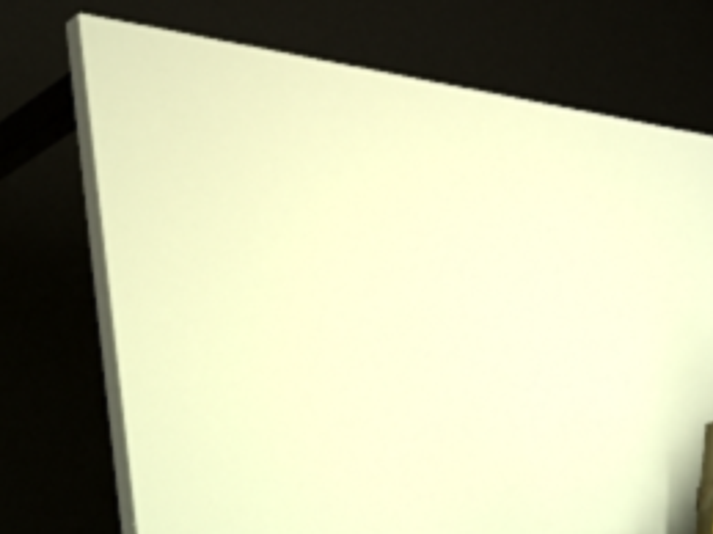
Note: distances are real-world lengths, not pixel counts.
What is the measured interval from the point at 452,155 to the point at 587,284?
0.246m

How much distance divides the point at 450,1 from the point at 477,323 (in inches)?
57.70

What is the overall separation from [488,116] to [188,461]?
667 millimetres

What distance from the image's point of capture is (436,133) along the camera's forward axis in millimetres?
2079

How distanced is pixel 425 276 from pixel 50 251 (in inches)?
31.40

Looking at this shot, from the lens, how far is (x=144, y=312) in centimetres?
171.7

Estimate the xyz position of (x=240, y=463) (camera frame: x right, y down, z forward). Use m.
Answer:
(-0.114, 0.194, 1.738)

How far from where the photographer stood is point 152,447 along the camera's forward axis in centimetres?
167.5

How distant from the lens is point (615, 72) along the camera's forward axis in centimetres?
365.5

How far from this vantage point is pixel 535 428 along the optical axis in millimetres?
2035

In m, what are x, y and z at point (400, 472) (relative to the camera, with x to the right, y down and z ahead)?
(0.047, 0.217, 1.876)

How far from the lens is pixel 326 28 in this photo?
3125 millimetres

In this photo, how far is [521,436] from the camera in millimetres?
2016

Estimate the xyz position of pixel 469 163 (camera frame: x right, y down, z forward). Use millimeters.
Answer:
(134, -122, 2101)

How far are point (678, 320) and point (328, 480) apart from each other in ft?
2.168

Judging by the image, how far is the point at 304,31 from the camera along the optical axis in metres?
3.086

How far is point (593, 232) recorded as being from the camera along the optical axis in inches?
87.24
